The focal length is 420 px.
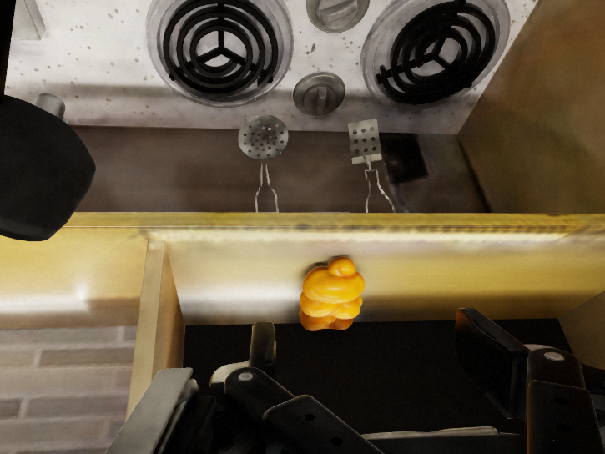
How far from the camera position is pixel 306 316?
270 mm

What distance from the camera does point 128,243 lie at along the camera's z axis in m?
0.21

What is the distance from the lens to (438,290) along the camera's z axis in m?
0.29

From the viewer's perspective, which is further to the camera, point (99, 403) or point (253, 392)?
point (99, 403)

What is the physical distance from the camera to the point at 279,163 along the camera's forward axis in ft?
1.49

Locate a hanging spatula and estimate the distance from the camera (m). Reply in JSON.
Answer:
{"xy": [363, 124], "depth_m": 0.405}

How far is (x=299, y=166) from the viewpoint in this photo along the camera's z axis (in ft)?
1.49

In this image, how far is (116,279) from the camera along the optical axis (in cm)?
24.2

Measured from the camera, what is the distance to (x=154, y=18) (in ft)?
1.15

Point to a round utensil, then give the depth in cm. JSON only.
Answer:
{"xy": [248, 142], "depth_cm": 38.7}

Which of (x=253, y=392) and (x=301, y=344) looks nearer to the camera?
(x=253, y=392)

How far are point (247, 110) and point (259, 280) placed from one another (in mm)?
255

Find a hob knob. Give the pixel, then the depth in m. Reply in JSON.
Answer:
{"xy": [324, 101], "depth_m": 0.431}

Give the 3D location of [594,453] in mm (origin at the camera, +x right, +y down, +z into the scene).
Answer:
(51, 40, 76)

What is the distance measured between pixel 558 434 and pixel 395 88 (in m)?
0.41

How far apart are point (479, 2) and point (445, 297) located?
0.26 meters

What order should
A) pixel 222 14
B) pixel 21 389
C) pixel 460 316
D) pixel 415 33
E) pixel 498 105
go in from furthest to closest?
pixel 498 105, pixel 415 33, pixel 222 14, pixel 21 389, pixel 460 316

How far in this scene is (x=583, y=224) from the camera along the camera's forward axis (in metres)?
0.24

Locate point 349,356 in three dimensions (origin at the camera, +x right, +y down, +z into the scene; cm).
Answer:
(3.4, 9.8, 31.6)

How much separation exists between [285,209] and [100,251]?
0.739ft
